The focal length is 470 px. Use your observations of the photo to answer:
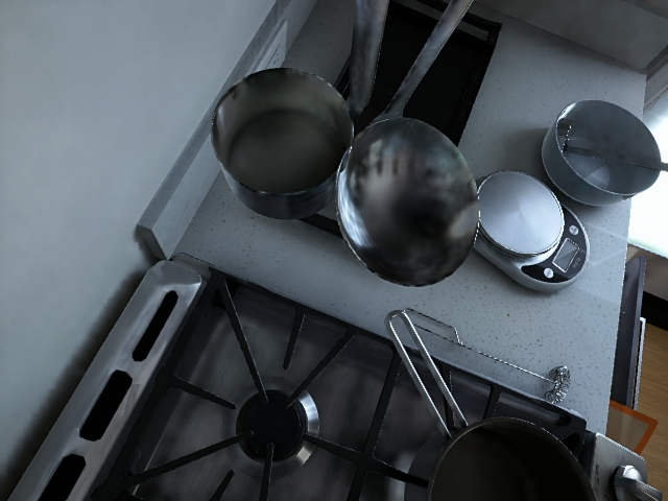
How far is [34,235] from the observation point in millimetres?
364

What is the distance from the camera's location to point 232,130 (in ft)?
0.857

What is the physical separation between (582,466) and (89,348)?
0.621 metres

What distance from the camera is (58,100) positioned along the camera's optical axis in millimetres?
331

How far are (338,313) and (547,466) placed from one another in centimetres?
29.8

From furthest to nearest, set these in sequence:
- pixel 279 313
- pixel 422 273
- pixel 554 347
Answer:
pixel 554 347, pixel 279 313, pixel 422 273

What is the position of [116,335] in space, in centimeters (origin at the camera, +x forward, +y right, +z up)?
(51.5, -24.1, -9.4)

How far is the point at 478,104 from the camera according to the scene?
0.806 m

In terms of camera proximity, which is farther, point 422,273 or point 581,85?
point 581,85

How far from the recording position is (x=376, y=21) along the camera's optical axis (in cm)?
18.2

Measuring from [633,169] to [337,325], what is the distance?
1.883 feet

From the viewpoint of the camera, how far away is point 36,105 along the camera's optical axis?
31.2 cm

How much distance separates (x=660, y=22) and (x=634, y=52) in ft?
0.223

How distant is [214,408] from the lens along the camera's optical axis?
595 mm

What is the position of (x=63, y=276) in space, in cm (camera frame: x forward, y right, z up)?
(42.7, -24.8, -2.3)

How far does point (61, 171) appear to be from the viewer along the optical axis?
36.4 centimetres
